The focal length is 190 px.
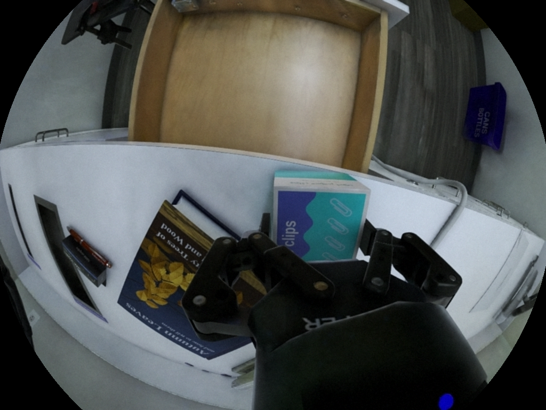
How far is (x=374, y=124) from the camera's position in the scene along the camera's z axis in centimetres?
22.7

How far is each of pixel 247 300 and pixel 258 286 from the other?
0.085 ft

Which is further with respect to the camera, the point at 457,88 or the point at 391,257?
the point at 457,88

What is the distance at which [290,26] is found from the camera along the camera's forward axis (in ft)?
0.787

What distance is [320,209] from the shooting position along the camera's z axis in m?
0.132

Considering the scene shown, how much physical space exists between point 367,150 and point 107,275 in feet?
1.626

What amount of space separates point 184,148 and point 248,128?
0.162 m

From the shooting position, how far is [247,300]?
189 mm

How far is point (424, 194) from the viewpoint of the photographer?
18.4 cm

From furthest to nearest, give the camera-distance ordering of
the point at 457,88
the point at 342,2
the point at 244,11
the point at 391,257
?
the point at 457,88, the point at 244,11, the point at 342,2, the point at 391,257

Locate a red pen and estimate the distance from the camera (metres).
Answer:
(96, 255), 0.224 metres

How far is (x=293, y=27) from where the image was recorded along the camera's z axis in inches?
9.45

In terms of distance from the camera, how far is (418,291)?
0.216ft

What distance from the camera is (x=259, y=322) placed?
6.2 centimetres

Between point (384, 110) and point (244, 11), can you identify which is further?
point (384, 110)

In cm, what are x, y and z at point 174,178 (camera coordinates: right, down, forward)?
(-10.5, -2.8, 18.6)

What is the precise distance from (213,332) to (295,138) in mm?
308

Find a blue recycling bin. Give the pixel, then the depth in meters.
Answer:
(474,123), 0.731 meters

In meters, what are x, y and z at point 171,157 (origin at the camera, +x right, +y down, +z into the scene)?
(-0.106, -0.050, 0.178)
